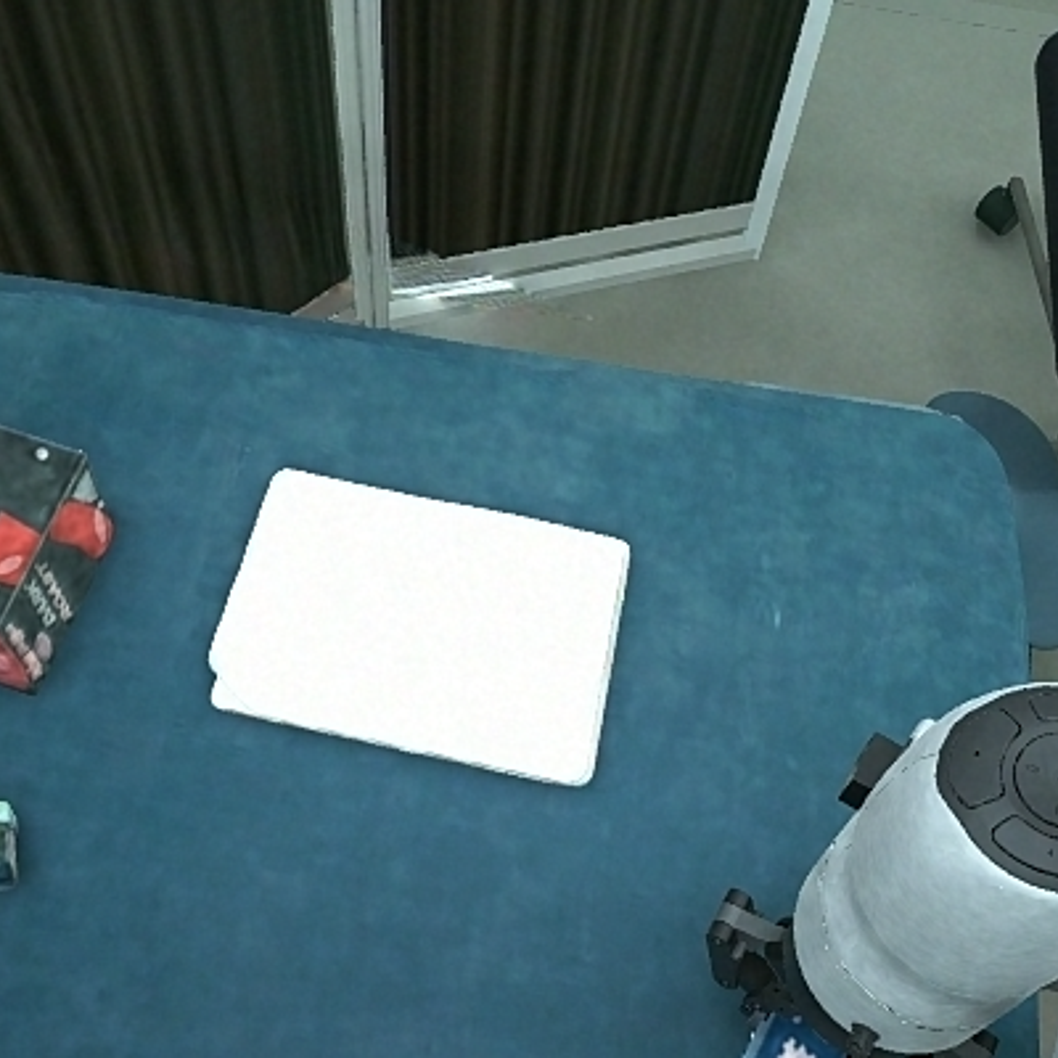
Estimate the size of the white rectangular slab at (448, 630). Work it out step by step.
Real size ≈ 22.0 cm
Edge pixels: (235, 583), (610, 666)
Apparent size = sqrt((610 - 235)^2 + (666 - 583)^2) = 384 px
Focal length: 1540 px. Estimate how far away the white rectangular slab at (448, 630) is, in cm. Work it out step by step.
Distance = focal length * real size / apparent size = 1540 * 22.0 / 384 = 88.2 cm
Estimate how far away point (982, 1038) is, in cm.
66.9
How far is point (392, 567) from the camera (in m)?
0.90
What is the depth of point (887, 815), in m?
0.50
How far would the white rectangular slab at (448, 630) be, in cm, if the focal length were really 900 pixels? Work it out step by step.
Distance = focal length * real size / apparent size = 900 * 22.0 / 384 = 51.6 cm
